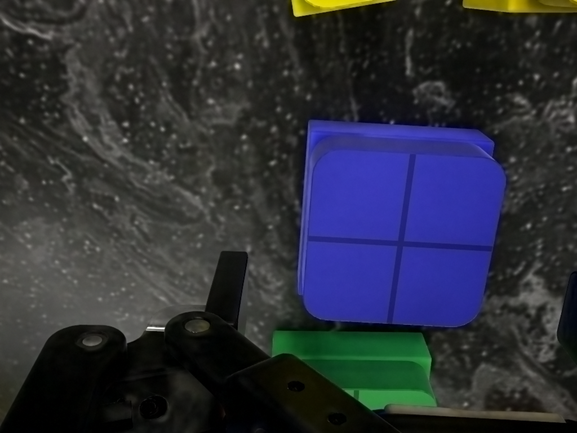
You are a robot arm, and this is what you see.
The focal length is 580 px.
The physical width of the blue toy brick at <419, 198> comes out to 63 mm.
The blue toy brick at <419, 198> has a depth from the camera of 184 mm.
